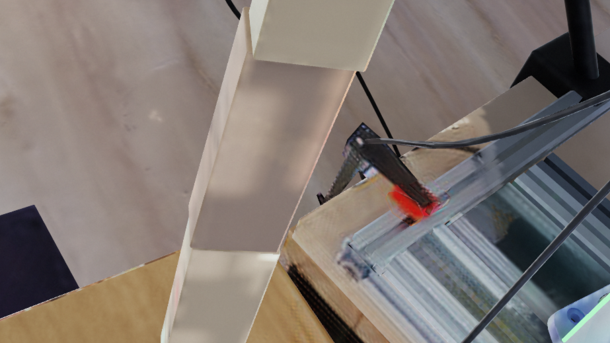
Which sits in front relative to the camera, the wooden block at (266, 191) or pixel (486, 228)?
the wooden block at (266, 191)
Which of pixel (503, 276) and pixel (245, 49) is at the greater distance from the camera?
pixel (503, 276)
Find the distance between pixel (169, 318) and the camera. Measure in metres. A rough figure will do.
about 0.28 m
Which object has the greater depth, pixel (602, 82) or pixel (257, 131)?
pixel (602, 82)
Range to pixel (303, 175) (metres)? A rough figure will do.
about 0.22 m
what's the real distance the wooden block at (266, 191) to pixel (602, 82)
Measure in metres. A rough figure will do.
about 0.81 m
